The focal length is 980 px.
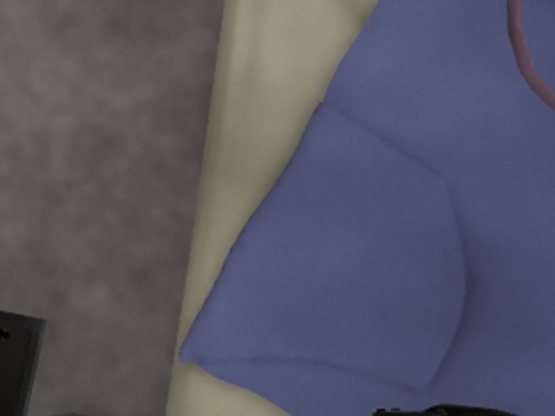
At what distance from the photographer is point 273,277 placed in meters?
0.653

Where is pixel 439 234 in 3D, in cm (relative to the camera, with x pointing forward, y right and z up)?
(65.7, 10.1, -1.5)

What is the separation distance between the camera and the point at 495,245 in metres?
0.657

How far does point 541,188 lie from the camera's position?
0.664 m

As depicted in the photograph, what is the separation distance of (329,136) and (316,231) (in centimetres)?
6.4

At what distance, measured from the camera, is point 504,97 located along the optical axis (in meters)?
0.675

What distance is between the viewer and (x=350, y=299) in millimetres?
651

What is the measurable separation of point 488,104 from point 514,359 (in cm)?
16.3

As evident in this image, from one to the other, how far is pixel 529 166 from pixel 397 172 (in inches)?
3.26

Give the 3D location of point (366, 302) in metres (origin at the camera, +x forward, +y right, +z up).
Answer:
(0.650, 0.054, -0.058)

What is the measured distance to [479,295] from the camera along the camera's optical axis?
0.651 m

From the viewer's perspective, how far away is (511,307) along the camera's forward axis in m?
0.650

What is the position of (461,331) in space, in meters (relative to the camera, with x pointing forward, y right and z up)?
(0.648, 0.110, -0.074)

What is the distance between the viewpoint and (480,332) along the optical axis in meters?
0.647

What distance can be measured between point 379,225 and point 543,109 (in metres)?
0.133

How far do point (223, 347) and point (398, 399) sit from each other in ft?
0.363

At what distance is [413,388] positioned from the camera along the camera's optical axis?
641mm
